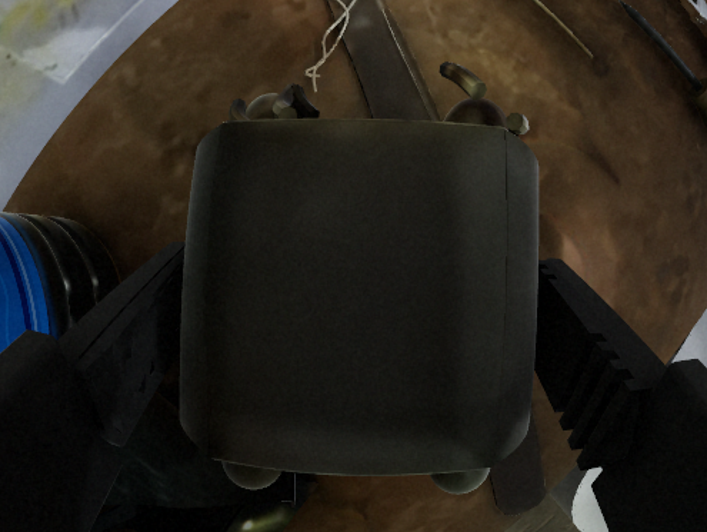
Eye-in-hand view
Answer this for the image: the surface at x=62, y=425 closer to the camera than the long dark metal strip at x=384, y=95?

Yes

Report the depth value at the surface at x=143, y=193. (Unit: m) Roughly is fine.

Approx. 0.15 m

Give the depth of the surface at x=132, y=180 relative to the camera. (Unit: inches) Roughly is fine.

Approx. 6 in

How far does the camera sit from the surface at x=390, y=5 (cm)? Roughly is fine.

Approx. 15 cm

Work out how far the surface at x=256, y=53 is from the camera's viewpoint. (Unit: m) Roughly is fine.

Approx. 0.15 m

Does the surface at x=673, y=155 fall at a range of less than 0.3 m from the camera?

Yes

